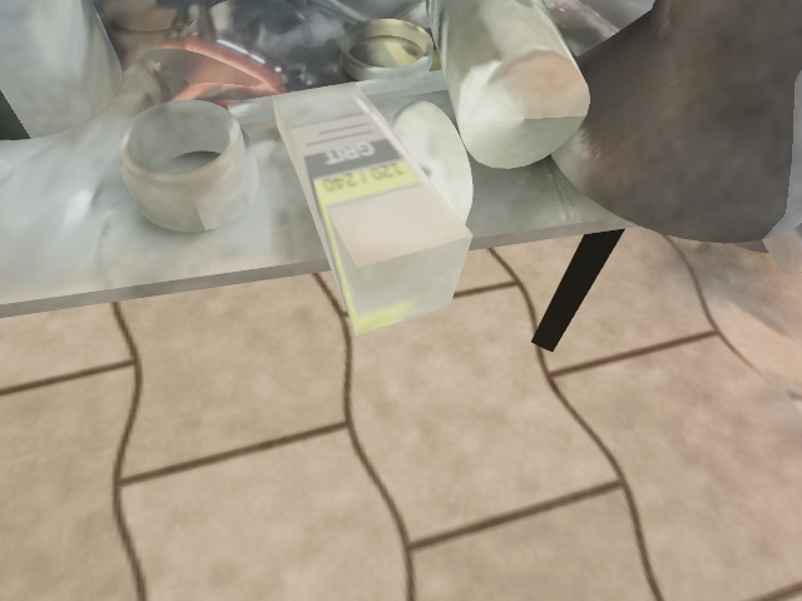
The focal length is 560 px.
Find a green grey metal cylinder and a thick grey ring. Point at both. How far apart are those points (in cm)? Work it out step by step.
Green grey metal cylinder: pixel (540, 108), depth ~ 30.9 cm
Thick grey ring: pixel (174, 197), depth ~ 29.6 cm
Offset across the image ~ 20.4 cm
Depth offset = 30.9 - 29.6 = 1.3 cm
Straight-line distance = sqrt(offset across the image**2 + depth offset**2) = sqrt(20.4**2 + 1.3**2) = 20.4 cm
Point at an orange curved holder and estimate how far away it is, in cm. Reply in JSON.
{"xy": [206, 85], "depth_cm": 38.0}
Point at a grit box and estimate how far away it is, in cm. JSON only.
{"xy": [409, 264], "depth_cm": 24.4}
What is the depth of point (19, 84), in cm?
32.2
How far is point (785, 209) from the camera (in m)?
0.308
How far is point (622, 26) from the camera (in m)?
0.435
